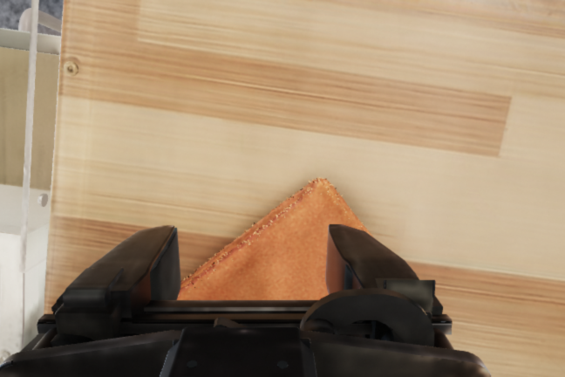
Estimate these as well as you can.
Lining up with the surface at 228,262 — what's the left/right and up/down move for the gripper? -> Left 0.014 meters / down 0.029 meters
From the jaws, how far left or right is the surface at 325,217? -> Right 0.032 meters
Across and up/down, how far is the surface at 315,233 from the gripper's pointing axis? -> Right 0.027 meters / down 0.015 meters
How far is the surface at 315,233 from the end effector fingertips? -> 0.065 meters
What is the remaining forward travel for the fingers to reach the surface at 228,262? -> 0.055 meters
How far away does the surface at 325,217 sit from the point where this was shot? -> 0.210 meters
